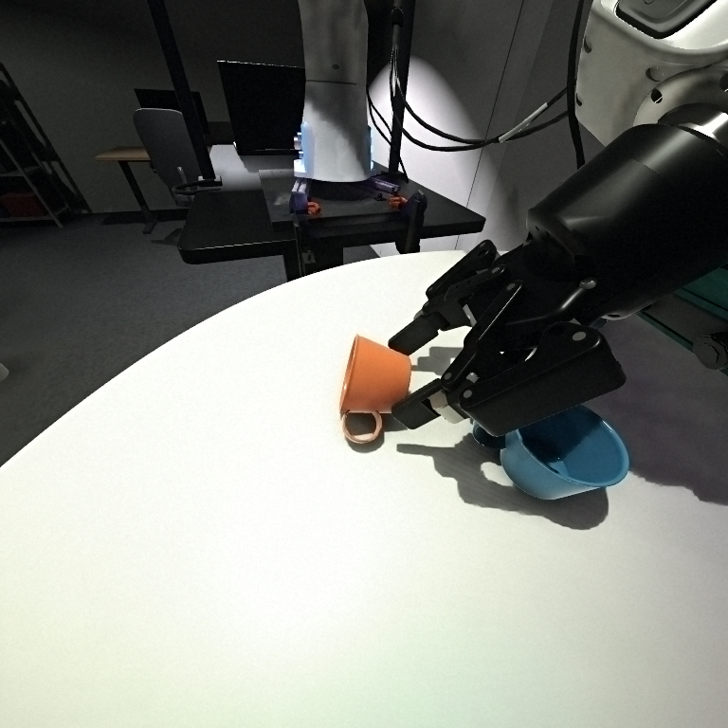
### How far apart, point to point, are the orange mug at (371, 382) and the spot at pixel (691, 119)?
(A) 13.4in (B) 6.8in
(B) 6.8in

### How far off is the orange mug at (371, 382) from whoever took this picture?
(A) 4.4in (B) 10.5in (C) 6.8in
(C) 6.8in

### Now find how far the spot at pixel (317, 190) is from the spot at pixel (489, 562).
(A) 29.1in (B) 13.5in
(A) 29.1in

